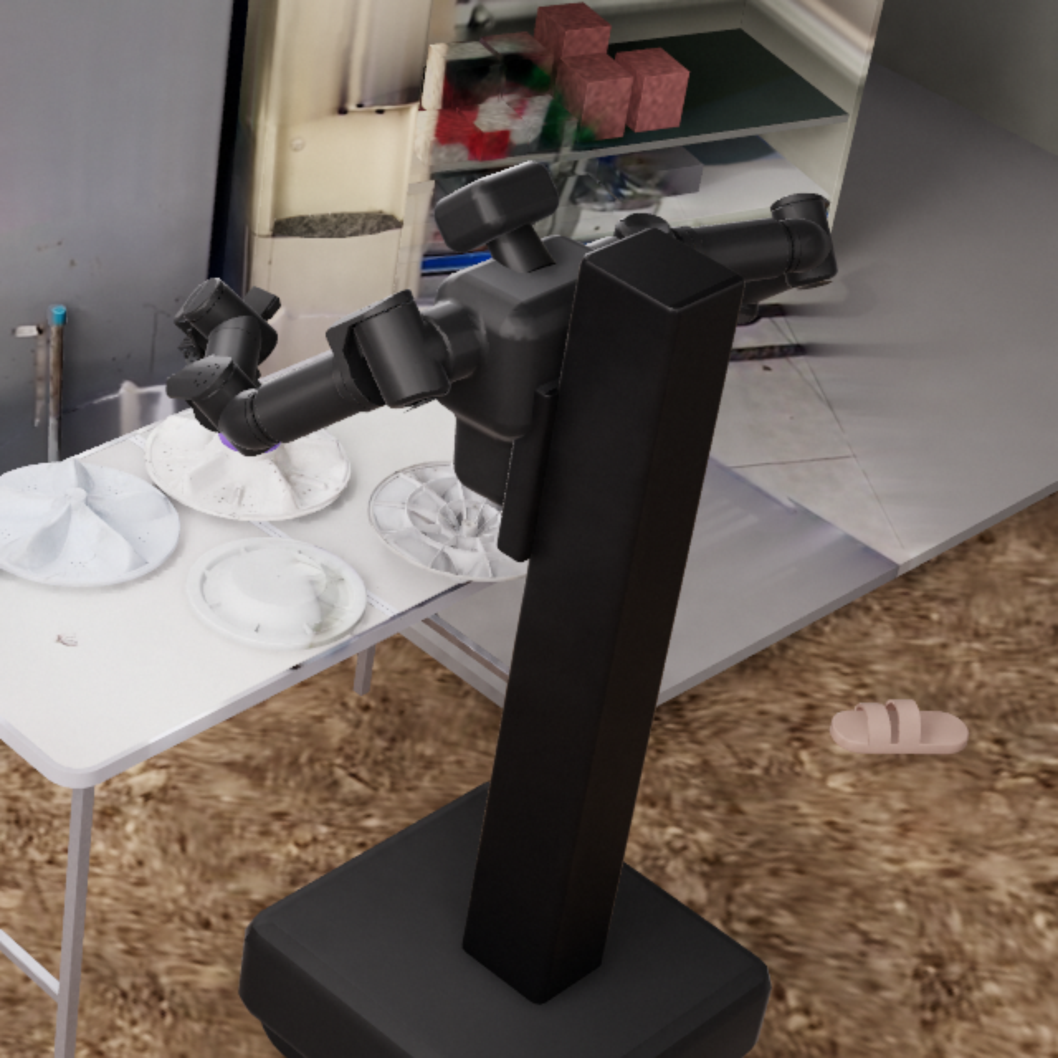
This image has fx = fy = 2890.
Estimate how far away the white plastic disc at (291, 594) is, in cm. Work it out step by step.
Real size ≈ 26.3 cm
Edge pixels: (185, 594), (366, 594)
Size in the image = 366 − 185 = 181 px
Depth = focal length × real size / size in the image = 2890 × 26.3 / 181 = 419.9 cm
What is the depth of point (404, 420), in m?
4.614
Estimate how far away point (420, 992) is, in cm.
417.9
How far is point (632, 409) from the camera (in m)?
3.637
